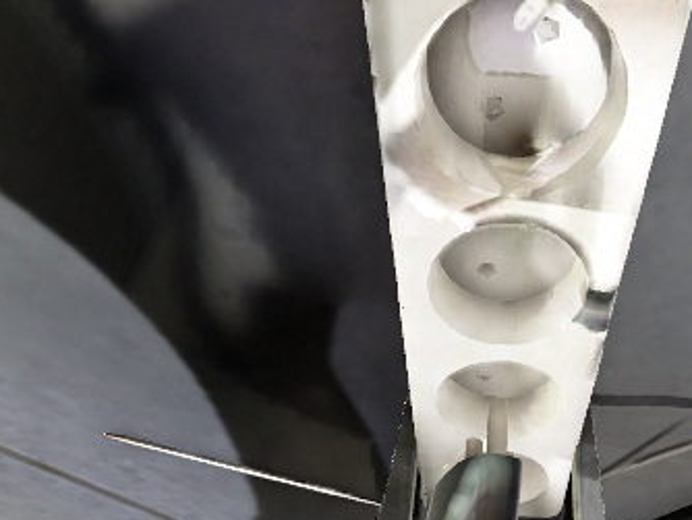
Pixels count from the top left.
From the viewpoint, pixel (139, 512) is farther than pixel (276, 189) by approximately 162 mm.
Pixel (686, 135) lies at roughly 125 mm from the camera.
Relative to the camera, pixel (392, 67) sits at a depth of 100 mm.
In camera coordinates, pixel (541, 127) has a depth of 115 mm.
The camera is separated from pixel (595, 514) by 151 mm.
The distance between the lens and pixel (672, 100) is 122 mm.
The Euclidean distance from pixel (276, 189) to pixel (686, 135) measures 116 mm.
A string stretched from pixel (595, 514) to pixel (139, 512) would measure 269 mm.
